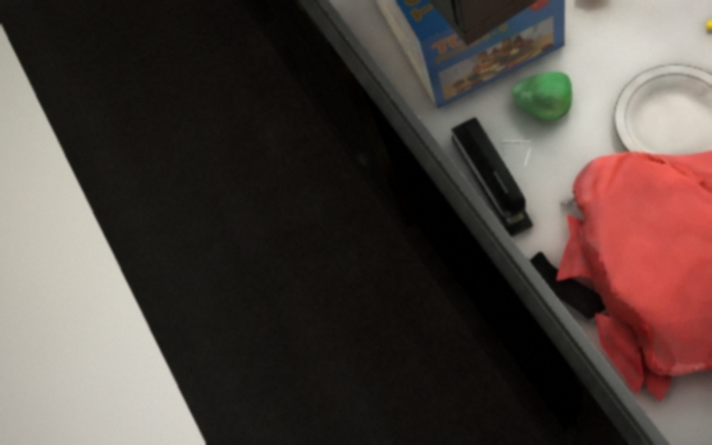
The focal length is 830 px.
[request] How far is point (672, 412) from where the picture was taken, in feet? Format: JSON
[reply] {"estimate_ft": 3.1}
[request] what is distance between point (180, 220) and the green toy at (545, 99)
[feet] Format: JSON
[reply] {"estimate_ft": 4.4}
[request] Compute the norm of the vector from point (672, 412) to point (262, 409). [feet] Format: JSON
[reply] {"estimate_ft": 3.9}
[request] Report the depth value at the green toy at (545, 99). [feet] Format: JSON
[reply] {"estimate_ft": 3.5}
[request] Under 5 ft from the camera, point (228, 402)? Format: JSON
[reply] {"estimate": false}
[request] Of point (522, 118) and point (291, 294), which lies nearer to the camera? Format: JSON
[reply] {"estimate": "point (522, 118)"}
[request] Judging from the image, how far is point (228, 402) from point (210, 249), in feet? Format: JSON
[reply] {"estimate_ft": 1.3}
